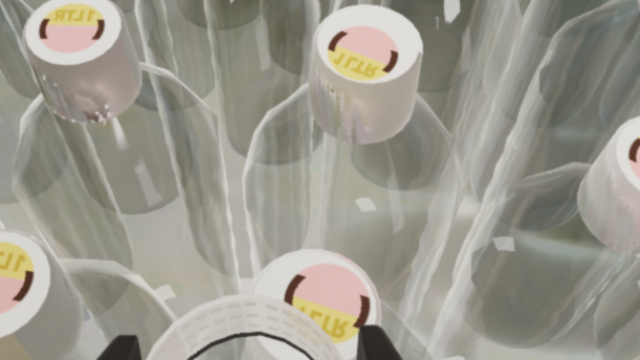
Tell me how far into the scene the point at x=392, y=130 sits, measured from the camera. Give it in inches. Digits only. 8.2
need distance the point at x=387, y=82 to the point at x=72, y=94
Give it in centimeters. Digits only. 8.6
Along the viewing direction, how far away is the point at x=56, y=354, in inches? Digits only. 7.0
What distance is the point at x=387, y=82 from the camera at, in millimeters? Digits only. 192
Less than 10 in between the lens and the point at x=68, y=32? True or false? true
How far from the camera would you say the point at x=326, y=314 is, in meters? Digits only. 0.159
